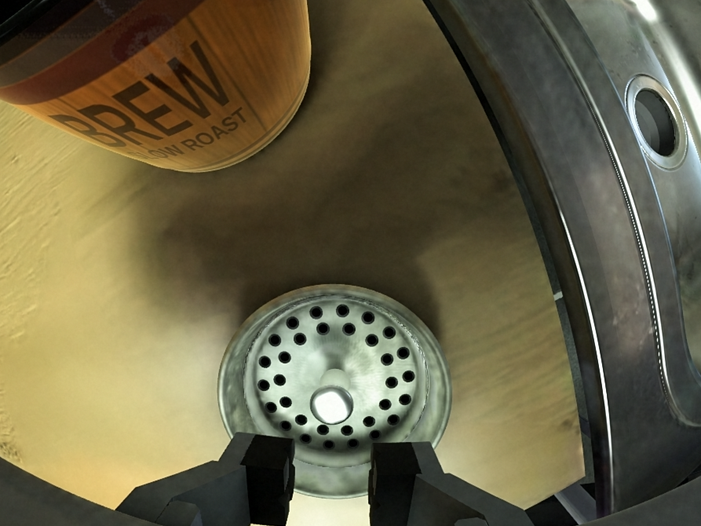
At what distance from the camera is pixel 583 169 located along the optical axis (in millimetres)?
144

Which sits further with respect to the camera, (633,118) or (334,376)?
(633,118)

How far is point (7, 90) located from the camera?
41mm

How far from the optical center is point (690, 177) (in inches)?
11.63

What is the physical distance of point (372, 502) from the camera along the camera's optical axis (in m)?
0.070

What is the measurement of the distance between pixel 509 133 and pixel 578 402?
134.5cm

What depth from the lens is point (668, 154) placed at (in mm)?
300

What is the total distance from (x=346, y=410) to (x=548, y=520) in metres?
0.293

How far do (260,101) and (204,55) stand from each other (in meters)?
0.035

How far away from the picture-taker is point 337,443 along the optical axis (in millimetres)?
137

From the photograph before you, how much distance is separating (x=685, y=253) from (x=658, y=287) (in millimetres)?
283

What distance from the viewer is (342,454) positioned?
136 mm

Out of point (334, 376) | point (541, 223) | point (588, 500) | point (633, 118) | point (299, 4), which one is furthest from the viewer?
point (633, 118)

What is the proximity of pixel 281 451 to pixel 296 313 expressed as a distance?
67mm

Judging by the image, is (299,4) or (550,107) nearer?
(299,4)

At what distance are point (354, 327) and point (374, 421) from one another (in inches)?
1.59

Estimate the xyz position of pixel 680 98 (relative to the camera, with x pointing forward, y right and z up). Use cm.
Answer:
(29.2, 42.5, 20.8)

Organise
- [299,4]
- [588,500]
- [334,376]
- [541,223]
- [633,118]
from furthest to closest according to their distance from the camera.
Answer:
[633,118] → [588,500] → [541,223] → [334,376] → [299,4]

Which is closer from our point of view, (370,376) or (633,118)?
(370,376)

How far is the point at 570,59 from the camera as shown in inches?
5.50

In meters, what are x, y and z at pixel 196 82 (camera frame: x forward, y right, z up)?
(0.067, -0.033, 0.039)

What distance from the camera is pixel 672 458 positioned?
0.151 m

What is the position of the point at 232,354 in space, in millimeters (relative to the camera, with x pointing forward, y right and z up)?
(113, -39, -30)
